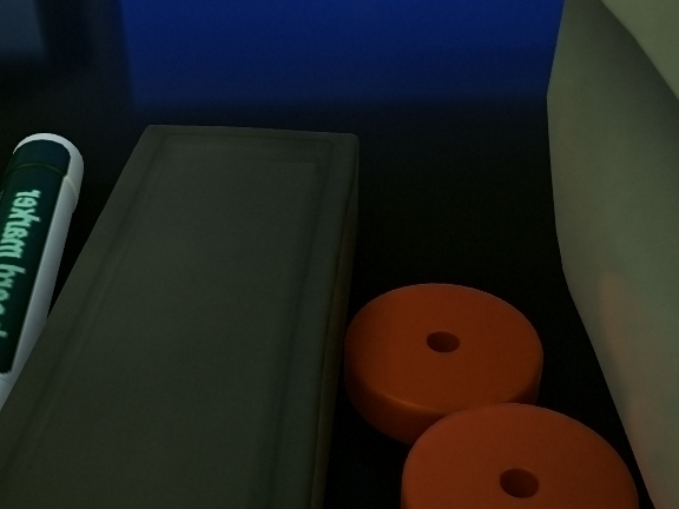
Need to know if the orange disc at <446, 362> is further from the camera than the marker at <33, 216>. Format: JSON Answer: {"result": false}
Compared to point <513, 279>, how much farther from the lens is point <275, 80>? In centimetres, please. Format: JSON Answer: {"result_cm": 8.1}
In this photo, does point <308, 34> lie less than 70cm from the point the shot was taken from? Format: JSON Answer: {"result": true}
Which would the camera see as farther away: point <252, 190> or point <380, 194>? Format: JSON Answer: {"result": "point <380, 194>"}
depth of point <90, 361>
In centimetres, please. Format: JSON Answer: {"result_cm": 15.4}
